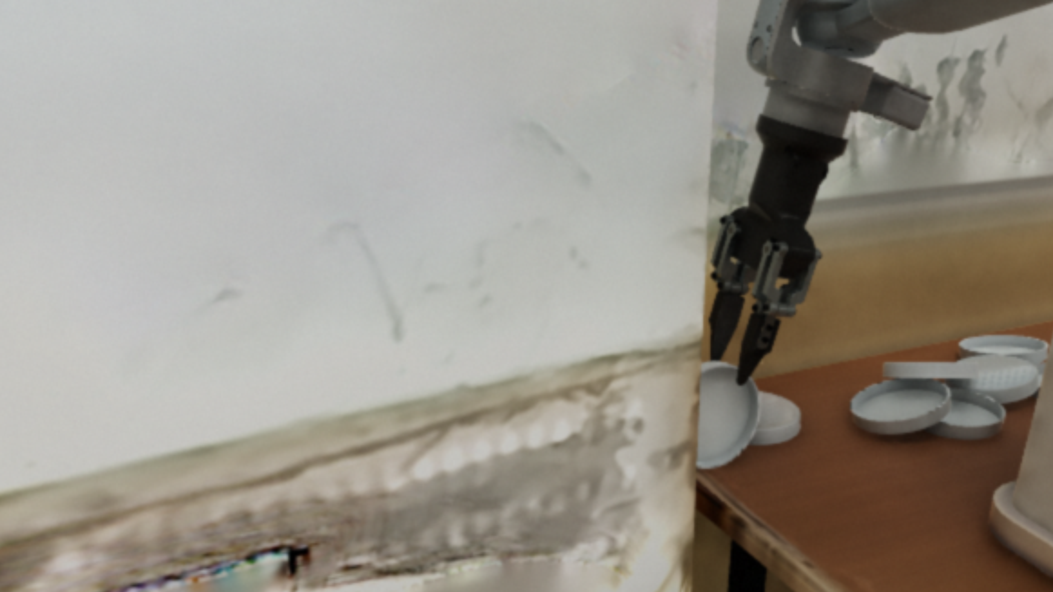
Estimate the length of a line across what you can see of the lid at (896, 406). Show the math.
Real span ≈ 9.2 cm
Edge pixels: (850, 406), (951, 406)
Span in pixels = 951 - 850 = 101 px
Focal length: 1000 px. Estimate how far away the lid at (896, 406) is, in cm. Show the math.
Distance = focal length × real span / span in pixels = 1000 × 9.2 / 101 = 91.1 cm
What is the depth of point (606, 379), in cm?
68.4
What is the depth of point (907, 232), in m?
1.09
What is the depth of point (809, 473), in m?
0.82
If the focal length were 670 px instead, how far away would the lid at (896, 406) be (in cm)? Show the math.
Distance = focal length × real span / span in pixels = 670 × 9.2 / 101 = 61.0 cm
